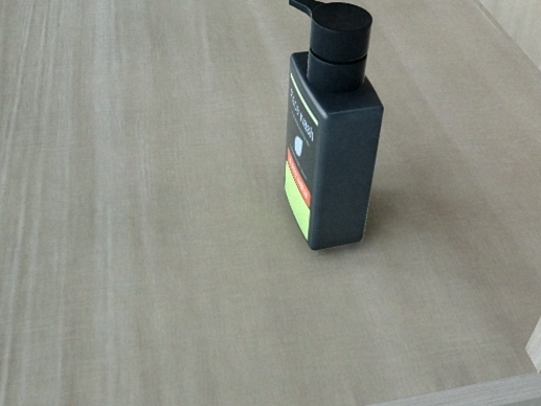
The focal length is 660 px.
How far does the dark pump bottle at 337,197 sit from the spot at pixel 239,10? A rough figure will do. About 0.31 m
What's the camera depth reading for the dark pump bottle at 337,197? A rough figure will do. About 0.36 m
Which is closest to the camera between the spot at pixel 386,307 and the spot at pixel 218,180? The spot at pixel 386,307
How far off is the spot at pixel 460,161 from whoever took this picture? A rough figure will do. About 0.46 m
